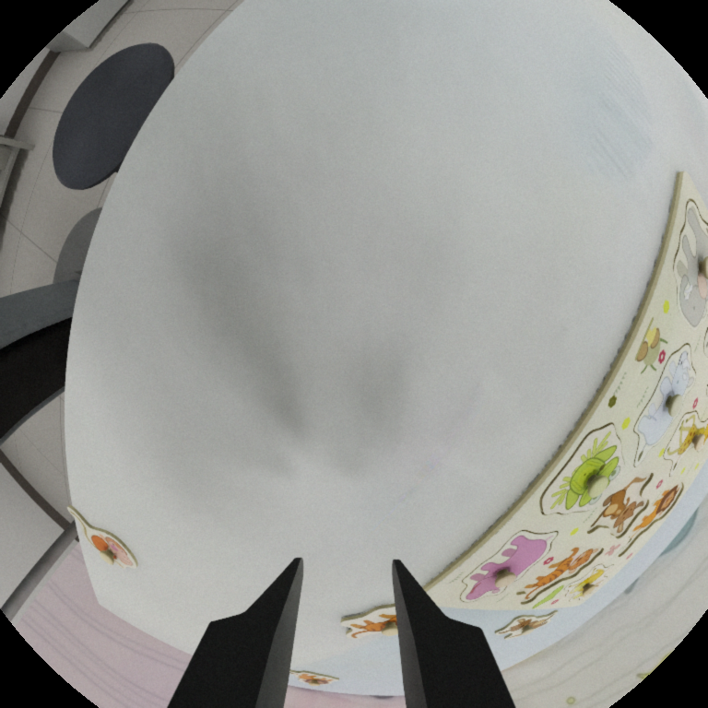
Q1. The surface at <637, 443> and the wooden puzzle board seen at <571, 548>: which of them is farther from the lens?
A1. The wooden puzzle board seen at <571, 548>.

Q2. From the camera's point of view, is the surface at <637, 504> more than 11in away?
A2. No.

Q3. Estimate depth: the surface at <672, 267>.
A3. 3.2in.

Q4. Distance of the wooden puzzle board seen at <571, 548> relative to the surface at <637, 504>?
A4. 2.5in.

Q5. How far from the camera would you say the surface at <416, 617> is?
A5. 1.6in.

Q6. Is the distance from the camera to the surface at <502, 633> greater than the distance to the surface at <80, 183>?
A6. No.

